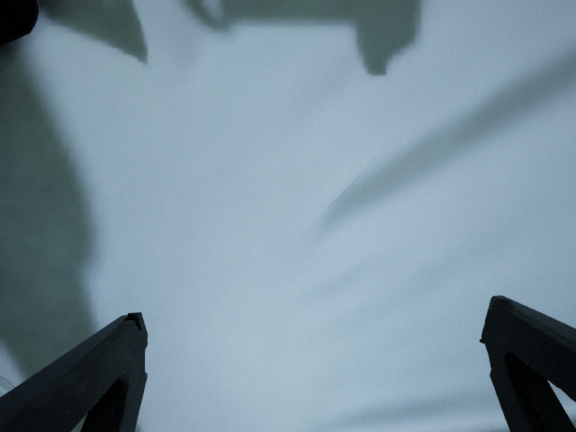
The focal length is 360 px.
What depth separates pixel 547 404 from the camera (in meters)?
0.08

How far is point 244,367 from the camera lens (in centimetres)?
22.7

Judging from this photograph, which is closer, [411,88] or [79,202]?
[411,88]

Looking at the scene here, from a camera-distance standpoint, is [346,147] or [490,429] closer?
[346,147]

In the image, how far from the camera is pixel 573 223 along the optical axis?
0.16 meters

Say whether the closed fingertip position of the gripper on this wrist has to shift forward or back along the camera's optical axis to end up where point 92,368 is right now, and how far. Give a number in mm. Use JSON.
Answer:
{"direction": "back", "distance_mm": 25}

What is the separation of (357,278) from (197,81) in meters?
0.13

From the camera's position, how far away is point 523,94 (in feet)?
0.47

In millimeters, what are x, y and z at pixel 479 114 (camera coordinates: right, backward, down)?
(80, -151, -42)

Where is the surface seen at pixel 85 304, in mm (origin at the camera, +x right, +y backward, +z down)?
(-121, -218, 53)

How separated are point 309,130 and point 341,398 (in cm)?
16.5

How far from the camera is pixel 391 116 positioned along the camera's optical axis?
0.16m

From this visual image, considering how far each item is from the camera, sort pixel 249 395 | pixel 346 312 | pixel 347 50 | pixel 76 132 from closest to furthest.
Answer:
pixel 347 50, pixel 76 132, pixel 346 312, pixel 249 395

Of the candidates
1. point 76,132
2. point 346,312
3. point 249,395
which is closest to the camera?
point 76,132

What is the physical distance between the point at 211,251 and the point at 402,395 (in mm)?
143

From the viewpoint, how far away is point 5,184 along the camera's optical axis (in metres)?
0.19

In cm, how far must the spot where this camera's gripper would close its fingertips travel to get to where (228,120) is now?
10.7

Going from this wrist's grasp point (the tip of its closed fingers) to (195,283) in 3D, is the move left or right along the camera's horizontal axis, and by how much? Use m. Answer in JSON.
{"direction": "left", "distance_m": 0.059}

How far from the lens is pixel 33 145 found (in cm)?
18.0

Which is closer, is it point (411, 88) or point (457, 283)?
point (411, 88)

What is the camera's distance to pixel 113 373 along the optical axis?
0.261 feet

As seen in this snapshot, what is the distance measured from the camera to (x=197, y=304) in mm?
211

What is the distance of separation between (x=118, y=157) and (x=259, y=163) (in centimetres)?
7.1

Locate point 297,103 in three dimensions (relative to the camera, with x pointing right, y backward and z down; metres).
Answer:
(0.004, -0.160, -0.050)

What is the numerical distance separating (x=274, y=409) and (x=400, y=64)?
216mm

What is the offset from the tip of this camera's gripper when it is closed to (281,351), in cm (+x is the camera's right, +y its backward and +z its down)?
(-1.1, -12.2, 5.3)

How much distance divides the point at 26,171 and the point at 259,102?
0.13 m
